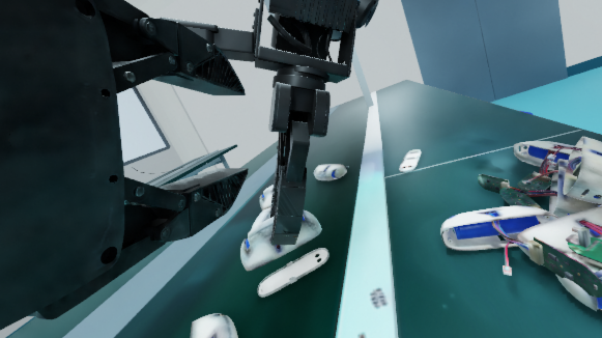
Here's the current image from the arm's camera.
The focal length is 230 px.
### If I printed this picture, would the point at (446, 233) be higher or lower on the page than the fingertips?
Lower.

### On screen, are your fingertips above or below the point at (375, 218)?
Above.

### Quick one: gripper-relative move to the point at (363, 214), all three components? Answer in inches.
4.7in right / 5.1in down / 6.7in forward.

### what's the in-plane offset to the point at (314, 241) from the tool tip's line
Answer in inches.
1.8in right / 6.4in down.

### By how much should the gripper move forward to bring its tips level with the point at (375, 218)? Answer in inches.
Approximately 5.9in.

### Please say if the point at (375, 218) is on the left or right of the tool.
Right.

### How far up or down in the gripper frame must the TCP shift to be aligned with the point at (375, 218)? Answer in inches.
5.1in down.

